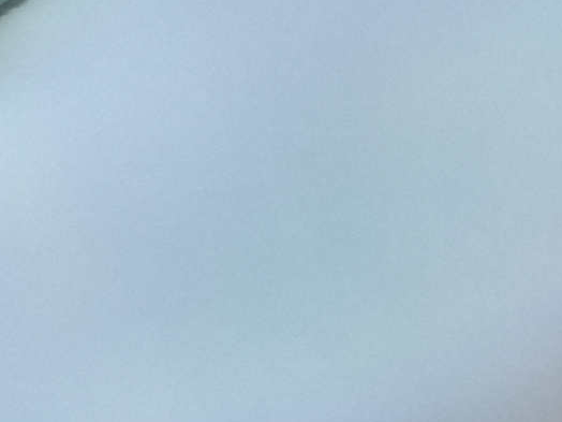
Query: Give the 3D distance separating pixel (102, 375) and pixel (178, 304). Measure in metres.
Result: 0.021 m
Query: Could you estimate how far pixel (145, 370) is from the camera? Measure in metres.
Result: 0.286 m
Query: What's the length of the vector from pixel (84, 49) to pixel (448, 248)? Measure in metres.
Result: 0.077 m
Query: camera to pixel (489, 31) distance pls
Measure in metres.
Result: 0.269 m
